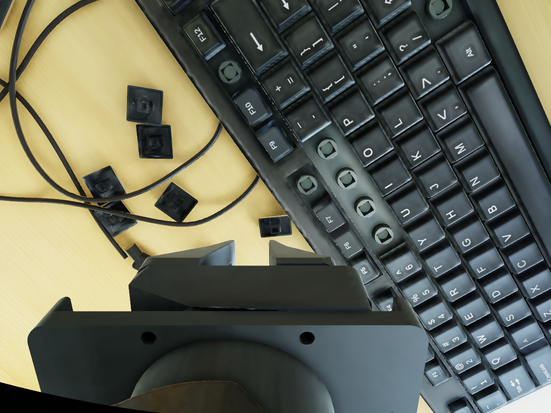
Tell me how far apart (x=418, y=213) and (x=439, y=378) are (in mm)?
109

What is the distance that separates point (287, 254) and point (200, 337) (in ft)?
0.154

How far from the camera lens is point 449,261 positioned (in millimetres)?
211

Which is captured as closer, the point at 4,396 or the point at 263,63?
the point at 4,396

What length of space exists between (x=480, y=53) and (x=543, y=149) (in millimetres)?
60

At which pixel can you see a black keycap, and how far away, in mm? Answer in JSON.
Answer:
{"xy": [268, 223], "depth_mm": 227}

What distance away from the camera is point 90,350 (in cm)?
10.1

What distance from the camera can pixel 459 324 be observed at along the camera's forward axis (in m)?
0.228

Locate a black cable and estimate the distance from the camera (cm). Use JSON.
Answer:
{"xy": [23, 23], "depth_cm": 18.8}

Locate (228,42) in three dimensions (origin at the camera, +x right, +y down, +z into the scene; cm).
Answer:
(-2.1, -7.4, 17.8)

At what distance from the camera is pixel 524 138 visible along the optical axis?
0.190 m

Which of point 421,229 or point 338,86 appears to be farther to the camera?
point 421,229

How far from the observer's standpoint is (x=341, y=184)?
20.2 cm

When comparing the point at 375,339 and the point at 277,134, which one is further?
the point at 277,134

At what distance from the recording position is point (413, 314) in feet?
0.340

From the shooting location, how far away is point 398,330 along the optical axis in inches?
3.87

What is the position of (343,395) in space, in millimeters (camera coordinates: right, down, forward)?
(18, 51, 106)

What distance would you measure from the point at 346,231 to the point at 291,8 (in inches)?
4.28

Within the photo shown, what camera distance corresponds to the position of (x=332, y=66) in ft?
0.585
